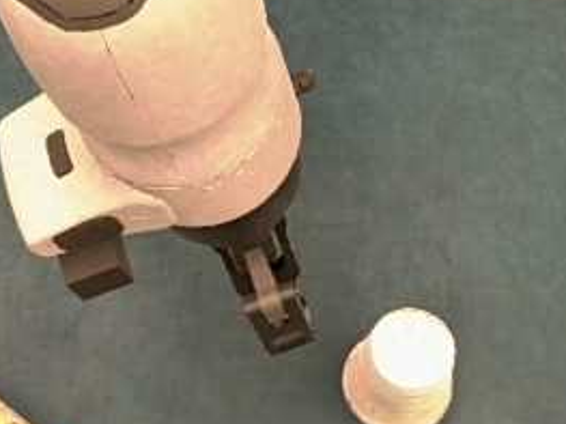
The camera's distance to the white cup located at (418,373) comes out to 766 mm.
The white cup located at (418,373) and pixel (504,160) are 219 mm apart.
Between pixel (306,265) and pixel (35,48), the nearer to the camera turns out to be pixel (35,48).
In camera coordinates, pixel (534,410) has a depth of 837 mm.
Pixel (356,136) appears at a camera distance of 918 mm.
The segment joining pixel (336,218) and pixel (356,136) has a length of 70 mm.
